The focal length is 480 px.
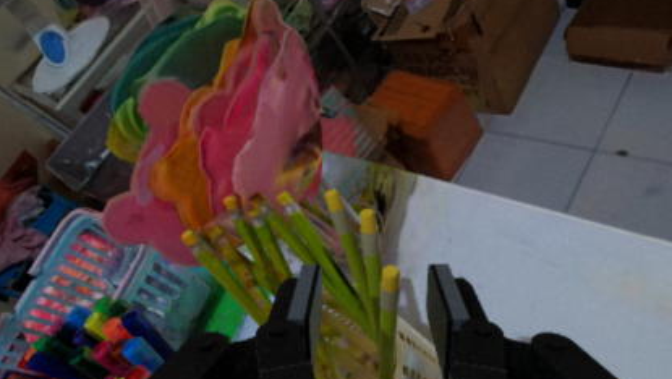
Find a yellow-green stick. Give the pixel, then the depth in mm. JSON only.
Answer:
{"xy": [391, 327], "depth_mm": 186}

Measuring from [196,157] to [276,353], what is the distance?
0.15m

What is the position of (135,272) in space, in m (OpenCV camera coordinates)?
(-0.133, 0.055, 0.324)

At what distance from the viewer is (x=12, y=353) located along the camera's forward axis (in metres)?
0.39

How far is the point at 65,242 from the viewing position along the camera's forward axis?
0.41 m

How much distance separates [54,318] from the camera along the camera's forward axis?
459 millimetres

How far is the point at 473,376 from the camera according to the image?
0.11 metres

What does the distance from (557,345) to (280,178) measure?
0.18 metres

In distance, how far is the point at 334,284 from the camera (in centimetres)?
23.7

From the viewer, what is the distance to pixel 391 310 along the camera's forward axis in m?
0.18

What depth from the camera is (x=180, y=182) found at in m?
0.24

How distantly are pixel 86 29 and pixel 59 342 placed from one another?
117.0 cm

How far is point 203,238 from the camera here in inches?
9.25

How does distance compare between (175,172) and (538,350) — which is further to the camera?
(175,172)

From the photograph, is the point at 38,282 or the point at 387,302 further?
the point at 38,282

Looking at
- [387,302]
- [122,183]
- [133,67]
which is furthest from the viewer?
[122,183]

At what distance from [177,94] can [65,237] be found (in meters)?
0.22

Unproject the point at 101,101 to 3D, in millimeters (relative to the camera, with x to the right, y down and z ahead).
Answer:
(-247, -93, 517)
